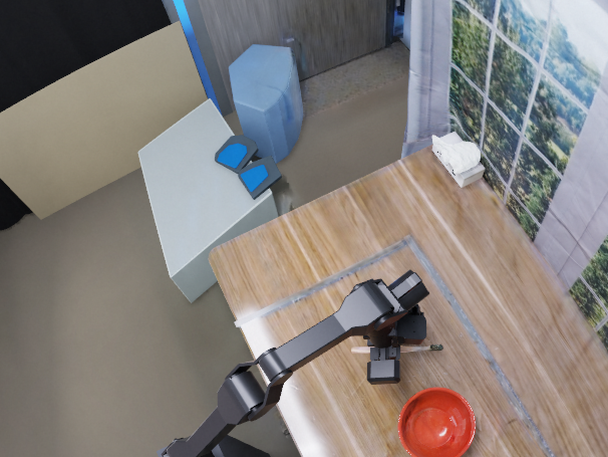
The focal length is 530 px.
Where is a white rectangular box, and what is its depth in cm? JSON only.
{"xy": [201, 174], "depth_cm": 217.4}
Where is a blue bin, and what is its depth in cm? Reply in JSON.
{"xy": [269, 126], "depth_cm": 224.2}
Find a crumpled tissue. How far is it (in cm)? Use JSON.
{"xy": [461, 156], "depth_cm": 126.2}
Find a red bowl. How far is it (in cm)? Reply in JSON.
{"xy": [424, 416], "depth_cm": 104.9}
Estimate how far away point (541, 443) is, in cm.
98.0
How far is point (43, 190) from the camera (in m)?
2.399
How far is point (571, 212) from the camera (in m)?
0.987
